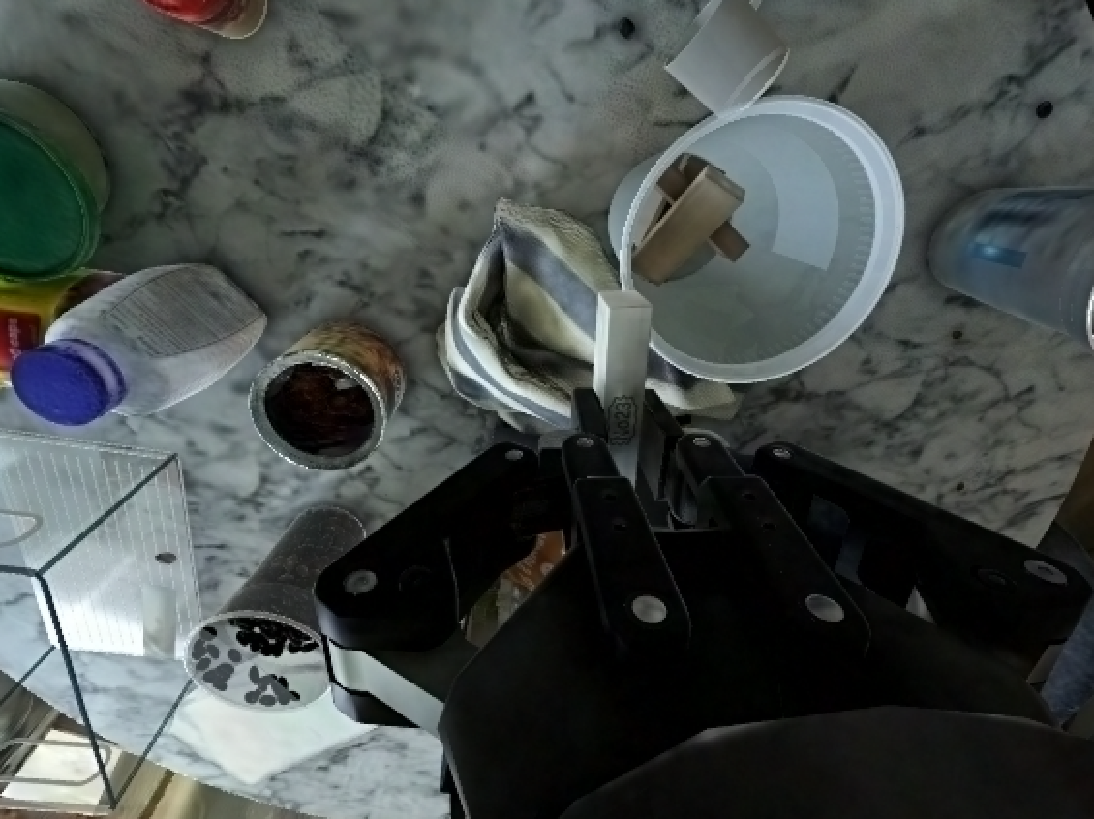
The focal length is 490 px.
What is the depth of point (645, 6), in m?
0.280
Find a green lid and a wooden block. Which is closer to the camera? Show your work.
Green lid: pixel (8, 217), depth ≈ 25.6 cm
Wooden block: pixel (626, 310), depth ≈ 13.8 cm
Compare the depths: 13.8 < 25.6
Answer: wooden block
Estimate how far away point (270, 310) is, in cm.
34.7
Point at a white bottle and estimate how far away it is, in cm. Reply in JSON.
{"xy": [171, 328], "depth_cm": 26.7}
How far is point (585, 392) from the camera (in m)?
0.161
